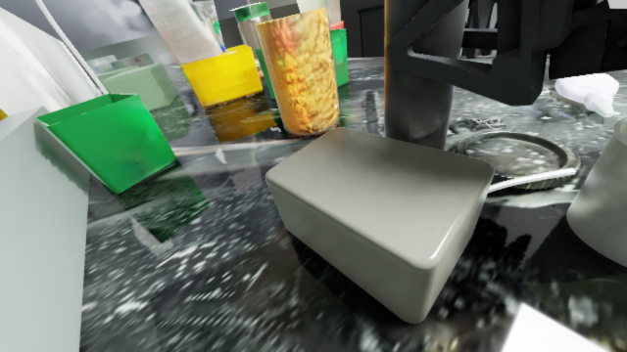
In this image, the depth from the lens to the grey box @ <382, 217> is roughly 4 in.
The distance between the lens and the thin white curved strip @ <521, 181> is 6 in.
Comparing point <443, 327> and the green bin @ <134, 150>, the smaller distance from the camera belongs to point <443, 327>.
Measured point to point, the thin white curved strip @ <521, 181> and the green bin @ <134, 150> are 14 in apart.
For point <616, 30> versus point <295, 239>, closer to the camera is point <616, 30>.
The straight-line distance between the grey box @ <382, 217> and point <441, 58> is 4 in.
